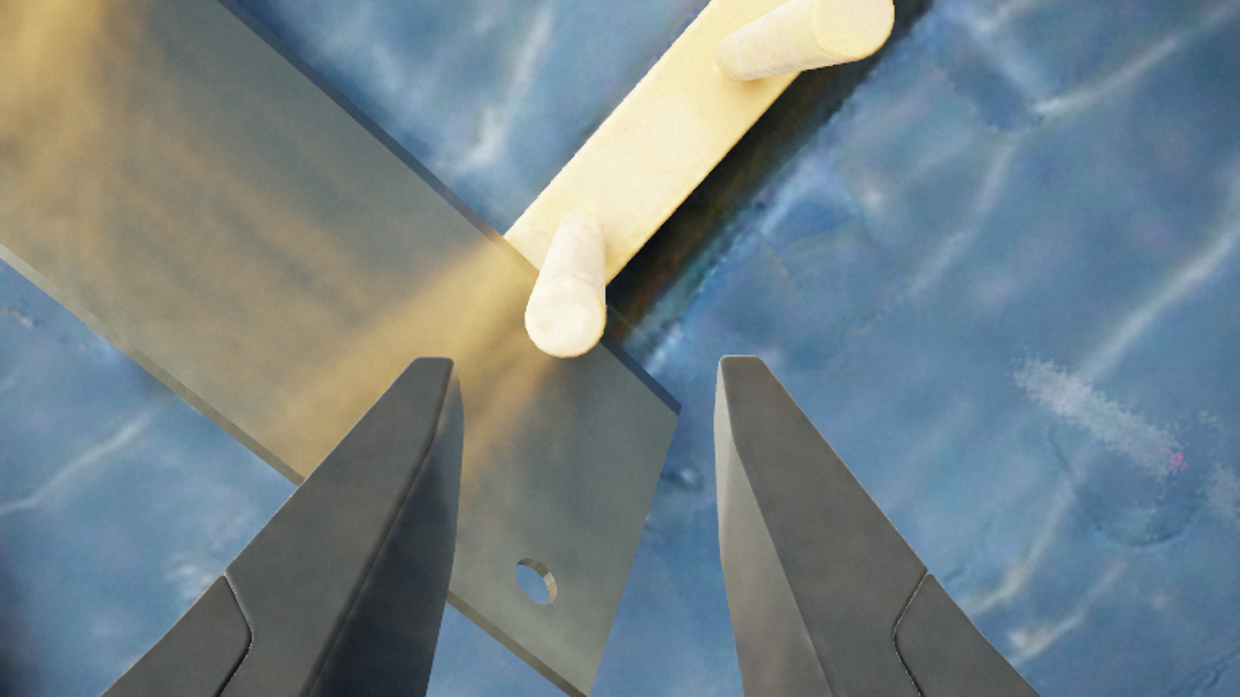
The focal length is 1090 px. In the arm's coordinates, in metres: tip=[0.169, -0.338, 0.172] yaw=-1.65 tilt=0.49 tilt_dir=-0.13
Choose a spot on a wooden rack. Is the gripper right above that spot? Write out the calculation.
Wooden rack: at (572, 254)
Going straight down, the gripper lands at: (591, 265)
Error right in the picture ≈ -0.003 m
Error up in the picture ≈ 0.012 m
Picture right, in the arm's axes = (cos(yaw), sin(yaw)) = (cos(-1.65), sin(-1.65)) = (-0.079, -0.997)
Picture up, in the arm's axes = (-sin(yaw), cos(yaw)) = (0.997, -0.079)
Move = error right × picture right + error up × picture up = -0.003 × (-0.079, -0.997) + 0.012 × (0.997, -0.079) = (0.012, 0.002) m
Goal = tip + move = (0.169, -0.338) + (0.012, 0.002) = (0.181, -0.336) m
Length of the move = √(0.012² + 0.002²) = 0.012 m
Lined up (within 0.02 m)? 0.012 < 0.02, so yes
